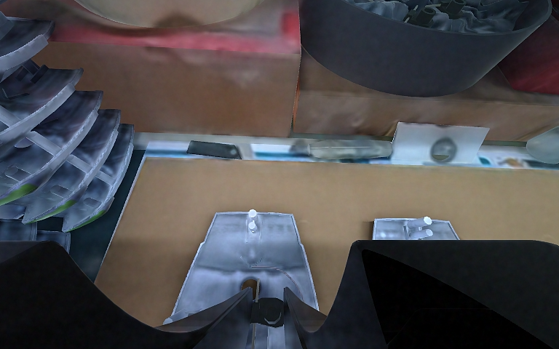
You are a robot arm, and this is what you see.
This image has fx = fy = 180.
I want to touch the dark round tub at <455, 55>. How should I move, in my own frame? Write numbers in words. right by one hundred thirty-six millimetres / up by one hundred forty-three millimetres / forward by seventy-four millimetres
